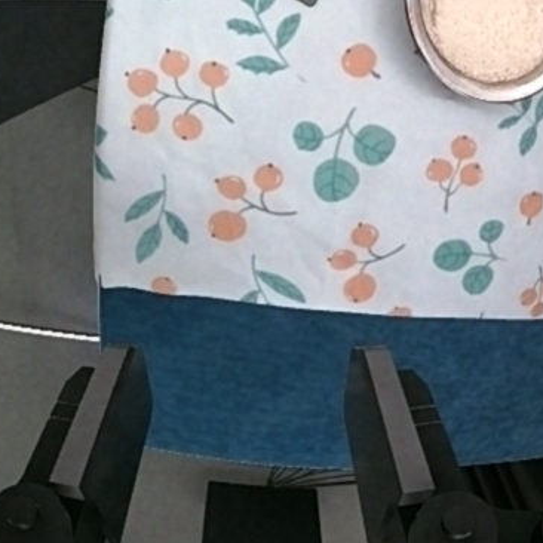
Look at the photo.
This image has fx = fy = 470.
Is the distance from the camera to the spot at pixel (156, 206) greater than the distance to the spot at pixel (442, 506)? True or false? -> true
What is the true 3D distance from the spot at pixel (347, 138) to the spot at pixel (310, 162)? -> 3.2 cm
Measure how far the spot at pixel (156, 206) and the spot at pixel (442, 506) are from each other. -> 32.0 cm
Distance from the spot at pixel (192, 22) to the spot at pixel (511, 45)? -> 22.0 cm
